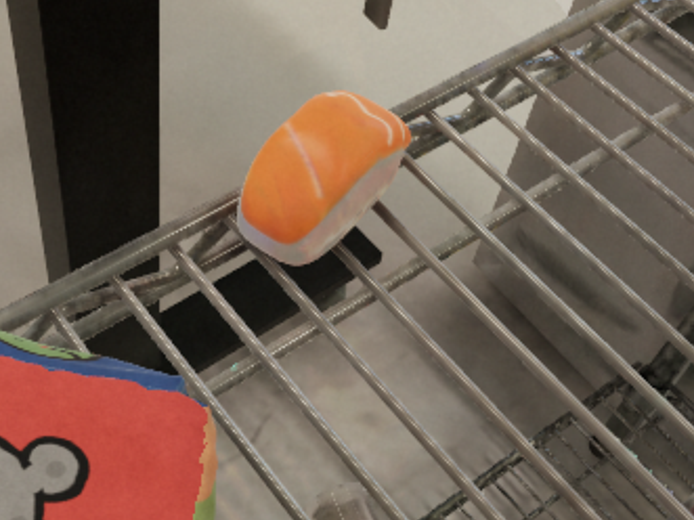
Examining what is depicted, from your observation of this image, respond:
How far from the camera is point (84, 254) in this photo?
77.8 centimetres

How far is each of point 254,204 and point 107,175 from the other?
0.460 metres

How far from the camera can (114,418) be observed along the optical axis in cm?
17.9

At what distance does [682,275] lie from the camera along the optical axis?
32.4 centimetres

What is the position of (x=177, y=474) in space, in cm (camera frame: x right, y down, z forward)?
(-2.9, 3.6, 17.5)

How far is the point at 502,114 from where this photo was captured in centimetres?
35.3

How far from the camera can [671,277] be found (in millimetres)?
1000

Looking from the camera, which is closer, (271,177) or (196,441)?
(196,441)

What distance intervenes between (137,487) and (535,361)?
0.497 feet

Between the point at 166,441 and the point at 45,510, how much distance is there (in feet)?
0.076

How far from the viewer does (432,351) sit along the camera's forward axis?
0.967 feet

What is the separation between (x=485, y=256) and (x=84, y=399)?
105.7 centimetres

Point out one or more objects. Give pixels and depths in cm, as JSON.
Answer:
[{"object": "orange sushi toy", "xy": [300, 217], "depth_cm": 28.9}]

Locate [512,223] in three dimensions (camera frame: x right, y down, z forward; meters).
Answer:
(0.174, -0.040, 1.151)

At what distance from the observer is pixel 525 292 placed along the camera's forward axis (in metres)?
1.189

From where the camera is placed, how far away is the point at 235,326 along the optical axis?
0.290 metres
